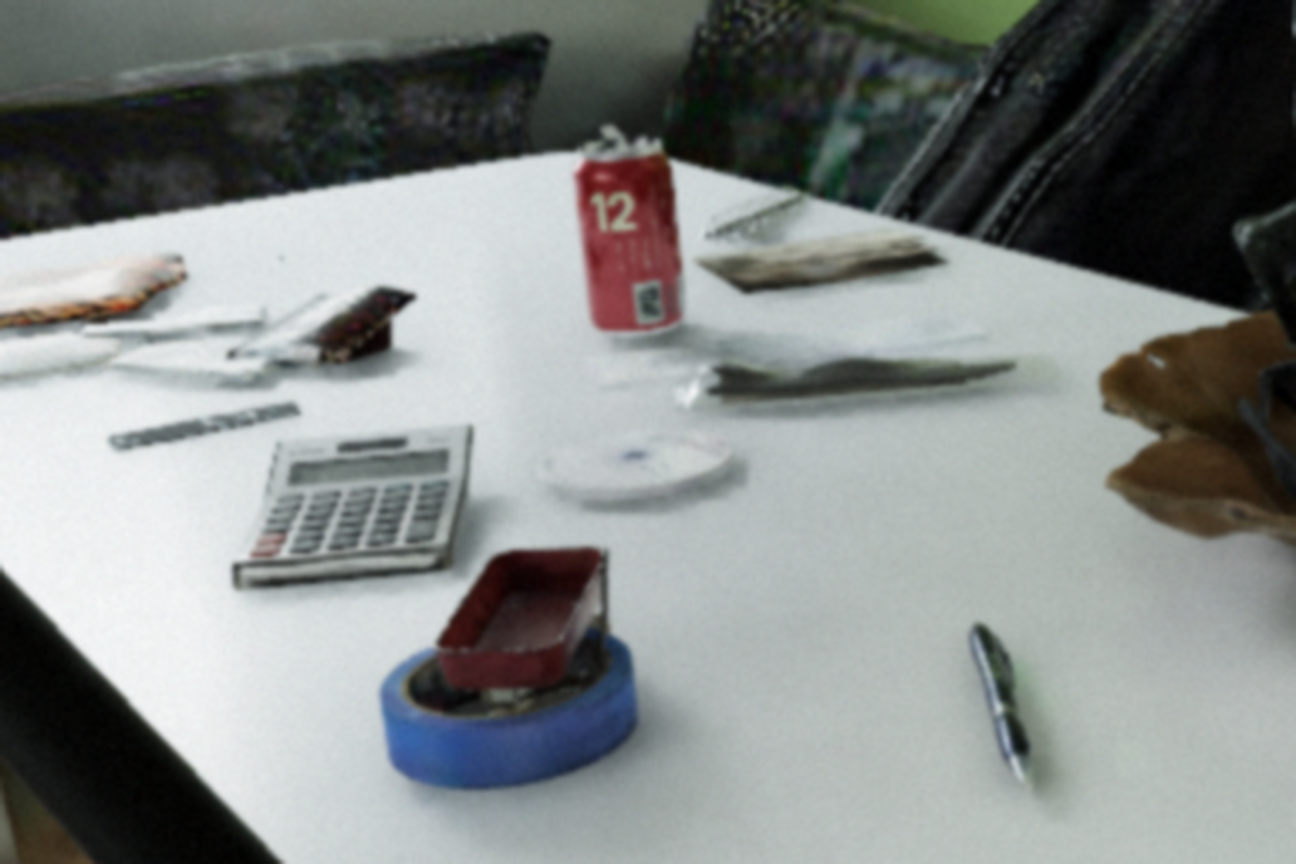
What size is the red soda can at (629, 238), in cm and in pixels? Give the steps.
Actual span ≈ 13.9 cm
Opposite edges: (615, 125), (641, 333)
Span in the image = √((641 - 615)² + (333 - 125)²) = 210 px
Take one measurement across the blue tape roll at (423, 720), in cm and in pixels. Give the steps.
Actual span ≈ 9.3 cm
Opposite edges: (385, 724), (637, 706)
Span in the image = √((637 - 385)² + (724 - 706)²) = 253 px
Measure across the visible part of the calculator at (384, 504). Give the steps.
Actual span ≈ 10.3 cm
Opposite edges: (256, 516), (468, 497)
Span in the image = √((468 - 256)² + (516 - 497)²) = 213 px
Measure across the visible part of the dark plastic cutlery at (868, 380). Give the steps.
Actual span ≈ 22.7 cm
Opposite edges: (675, 385), (1062, 376)
Span in the image = √((1062 - 675)² + (385 - 376)²) = 387 px
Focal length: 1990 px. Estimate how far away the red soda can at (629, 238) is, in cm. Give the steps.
Distance = focal length · actual span / span in the image = 1990 · 13.9 / 210 = 131.7 cm
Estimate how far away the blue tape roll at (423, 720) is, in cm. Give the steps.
Distance = focal length · actual span / span in the image = 1990 · 9.3 / 253 = 73.2 cm
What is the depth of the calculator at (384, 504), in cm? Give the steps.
Distance = focal length · actual span / span in the image = 1990 · 10.3 / 213 = 96.2 cm
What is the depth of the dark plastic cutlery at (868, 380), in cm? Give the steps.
Distance = focal length · actual span / span in the image = 1990 · 22.7 / 387 = 116.7 cm
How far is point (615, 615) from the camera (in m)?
0.875
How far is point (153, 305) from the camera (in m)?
1.488
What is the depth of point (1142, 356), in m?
1.007
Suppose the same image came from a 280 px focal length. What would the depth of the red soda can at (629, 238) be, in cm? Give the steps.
Distance = focal length · actual span / span in the image = 280 · 13.9 / 210 = 18.5 cm
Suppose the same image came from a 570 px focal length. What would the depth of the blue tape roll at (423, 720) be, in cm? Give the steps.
Distance = focal length · actual span / span in the image = 570 · 9.3 / 253 = 21.0 cm
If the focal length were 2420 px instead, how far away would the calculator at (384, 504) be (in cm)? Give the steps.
Distance = focal length · actual span / span in the image = 2420 · 10.3 / 213 = 117.0 cm
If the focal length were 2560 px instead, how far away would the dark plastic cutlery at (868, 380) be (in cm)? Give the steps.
Distance = focal length · actual span / span in the image = 2560 · 22.7 / 387 = 150.2 cm
